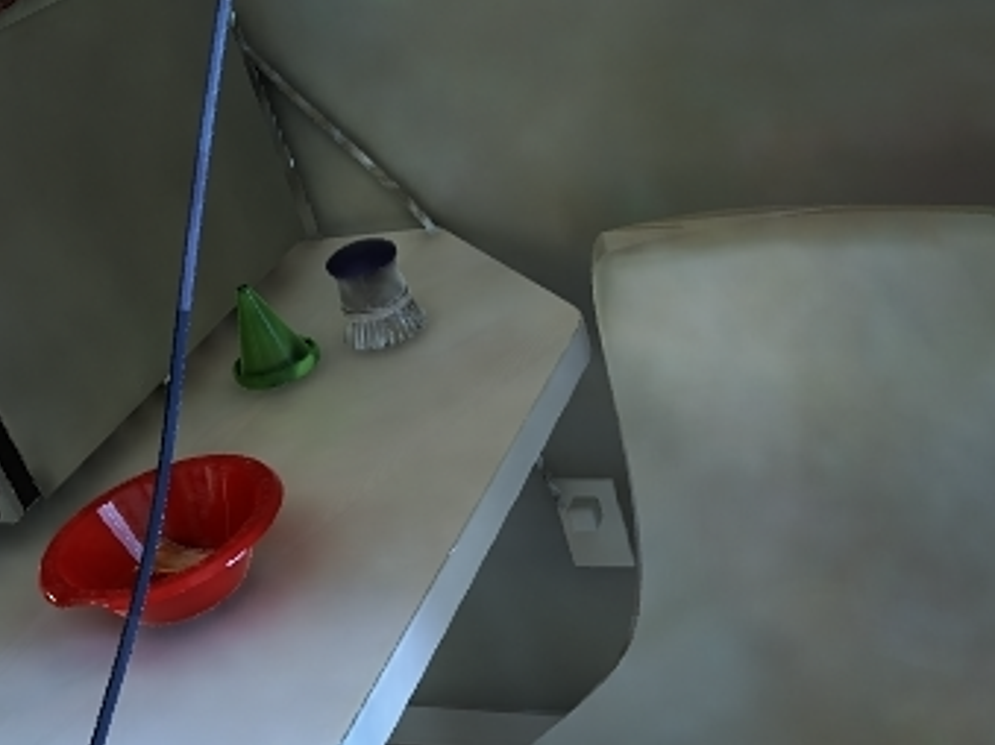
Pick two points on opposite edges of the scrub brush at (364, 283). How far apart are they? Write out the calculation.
True size ≈ 8.8 cm
Edges: (347, 243), (392, 345)
Size in pixels = √((392 - 347)² + (345 - 243)²) = 111 px
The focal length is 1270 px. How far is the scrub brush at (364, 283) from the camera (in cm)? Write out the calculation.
Distance from the camera = focal length × true size / size in pixels = 1270 × 8.8 / 111 = 100.7 cm
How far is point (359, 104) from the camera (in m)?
1.17
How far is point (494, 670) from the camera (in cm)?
154.1
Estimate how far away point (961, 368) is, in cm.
83.9
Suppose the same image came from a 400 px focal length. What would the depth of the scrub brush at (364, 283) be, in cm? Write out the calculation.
Distance from the camera = focal length × true size / size in pixels = 400 × 8.8 / 111 = 31.7 cm
